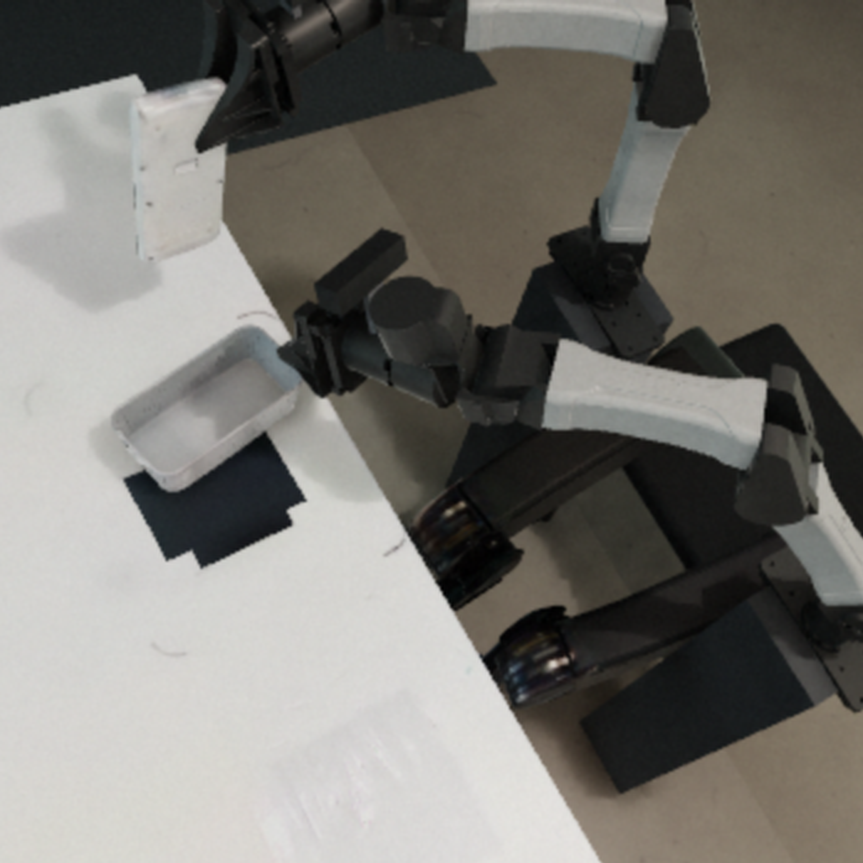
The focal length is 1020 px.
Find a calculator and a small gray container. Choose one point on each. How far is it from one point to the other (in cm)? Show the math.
Calculator: pixel (164, 174), depth ≈ 91.0 cm
Small gray container: pixel (189, 421), depth ≈ 107.5 cm
Gap in the image plane ≈ 21.9 cm
Depth gap = 107.5 − 91.0 = 16.5 cm
Straight-line distance = √(gap in the image plane² + depth gap²) = √(21.9² + 16.5²) = 27.4 cm
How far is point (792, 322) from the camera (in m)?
2.328
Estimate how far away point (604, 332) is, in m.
1.312
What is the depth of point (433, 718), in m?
0.999
